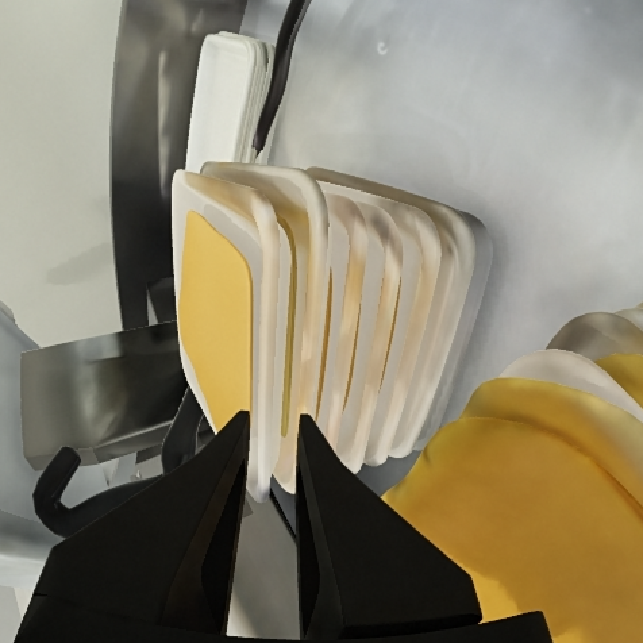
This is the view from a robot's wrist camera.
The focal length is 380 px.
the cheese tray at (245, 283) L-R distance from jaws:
1.1 centimeters left
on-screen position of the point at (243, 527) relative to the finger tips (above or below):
Below
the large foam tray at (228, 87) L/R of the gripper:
Left
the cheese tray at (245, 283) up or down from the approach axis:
Up
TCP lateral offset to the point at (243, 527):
3.9 centimeters left
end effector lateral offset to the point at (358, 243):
2.6 centimeters right
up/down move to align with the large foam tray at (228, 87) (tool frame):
13.8 centimeters up
